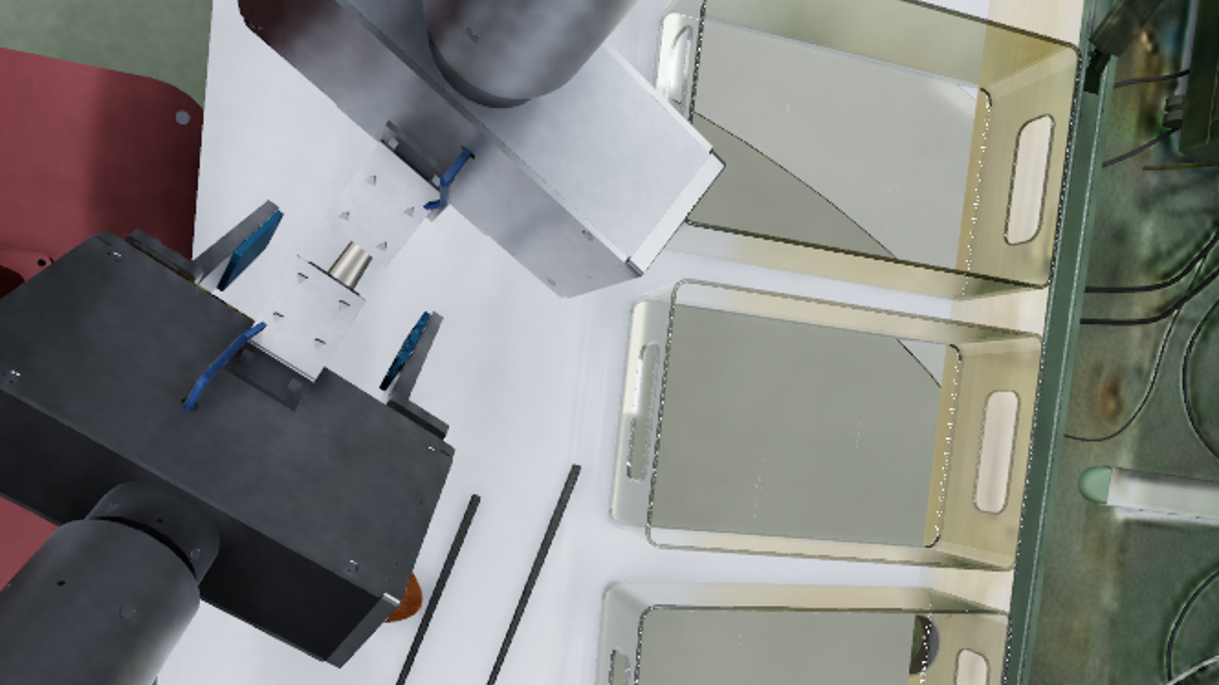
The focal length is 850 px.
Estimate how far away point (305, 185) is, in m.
0.492
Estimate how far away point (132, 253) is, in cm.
28.9
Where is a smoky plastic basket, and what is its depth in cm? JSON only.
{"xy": [849, 427], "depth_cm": 59.3}
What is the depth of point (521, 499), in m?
0.540
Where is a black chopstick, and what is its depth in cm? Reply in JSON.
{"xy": [459, 544], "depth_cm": 52.6}
